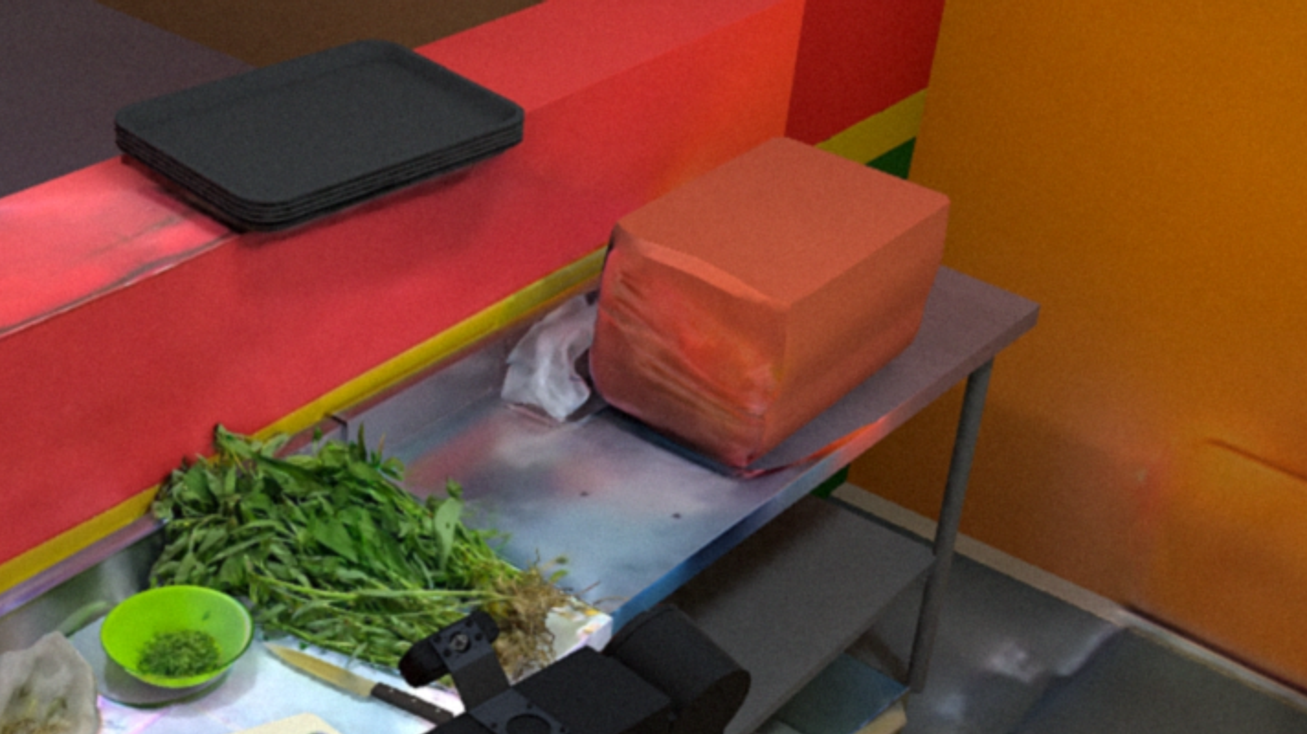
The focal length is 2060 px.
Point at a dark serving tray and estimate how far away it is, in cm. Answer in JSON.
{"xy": [252, 140], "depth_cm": 270.1}
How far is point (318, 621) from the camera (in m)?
2.579
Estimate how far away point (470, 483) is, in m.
2.897
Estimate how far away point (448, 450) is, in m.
2.962
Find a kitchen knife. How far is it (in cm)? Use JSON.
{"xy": [382, 694], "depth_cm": 248.1}
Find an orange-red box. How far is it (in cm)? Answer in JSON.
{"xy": [735, 318], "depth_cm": 283.7}
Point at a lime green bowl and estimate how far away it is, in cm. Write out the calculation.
Position in the image: (149, 619)
Opposite edges: (99, 636), (252, 636)
Apparent size = 252 − 99 = 153 px
Real size ≈ 18.1 cm
Distance from the camera = focal length × real size ÷ apparent size = 2060 × 18.1 ÷ 153 = 243.7 cm
